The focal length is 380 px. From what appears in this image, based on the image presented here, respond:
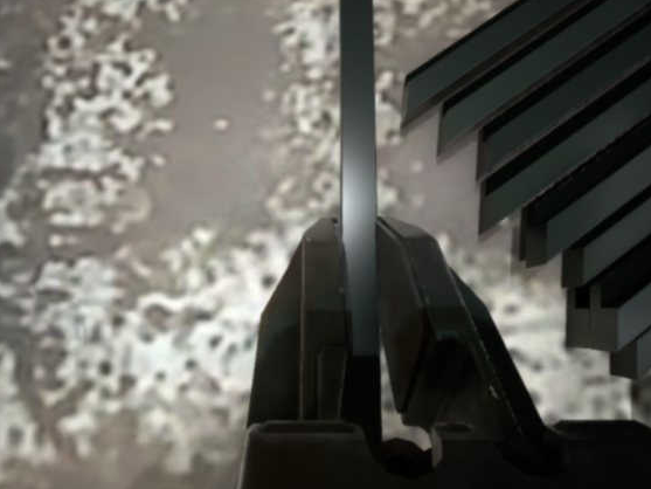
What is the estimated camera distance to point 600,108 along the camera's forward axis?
0.120 metres

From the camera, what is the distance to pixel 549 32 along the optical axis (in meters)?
0.125

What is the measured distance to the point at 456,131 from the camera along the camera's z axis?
112 millimetres

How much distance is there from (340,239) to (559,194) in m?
0.064

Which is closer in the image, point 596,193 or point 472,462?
point 472,462

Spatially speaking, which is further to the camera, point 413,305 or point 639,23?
point 639,23

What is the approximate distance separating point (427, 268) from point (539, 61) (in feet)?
0.287

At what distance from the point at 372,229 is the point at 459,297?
0.042m

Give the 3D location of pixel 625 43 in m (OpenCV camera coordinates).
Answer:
(0.091, -0.061, 0.117)

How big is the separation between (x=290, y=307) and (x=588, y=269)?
8.6 cm

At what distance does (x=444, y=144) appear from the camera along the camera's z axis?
0.371 feet

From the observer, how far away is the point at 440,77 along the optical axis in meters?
0.115

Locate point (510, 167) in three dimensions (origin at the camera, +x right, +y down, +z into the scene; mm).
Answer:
(56, -23, 116)

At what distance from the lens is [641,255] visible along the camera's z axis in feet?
0.331

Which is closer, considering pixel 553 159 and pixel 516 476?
pixel 516 476

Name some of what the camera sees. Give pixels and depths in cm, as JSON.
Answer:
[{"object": "long dark strip", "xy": [569, 89], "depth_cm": 11.4}]

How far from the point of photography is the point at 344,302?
65 millimetres

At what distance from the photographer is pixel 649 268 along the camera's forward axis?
3.95 inches
